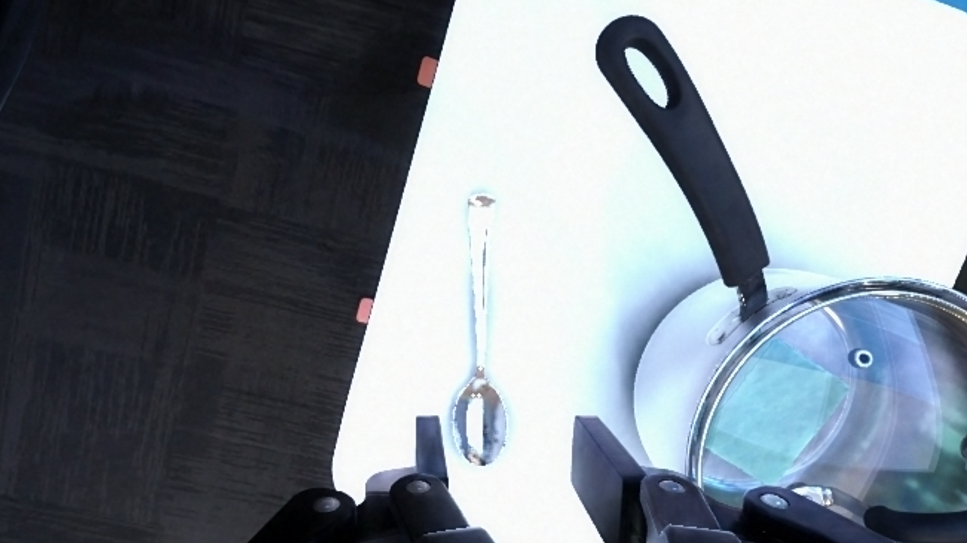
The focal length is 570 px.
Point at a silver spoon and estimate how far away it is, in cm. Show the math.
Position in the image: (477, 441)
Endpoints: (479, 194), (479, 465)
Span in pixels = 465 - 194 = 271 px
Real span ≈ 17.3 cm
Distance from the camera = focal length × real span / span in pixels = 570 × 17.3 / 271 = 36.4 cm
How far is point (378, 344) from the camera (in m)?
0.37
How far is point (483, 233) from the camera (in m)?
0.36
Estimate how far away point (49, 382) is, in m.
1.00
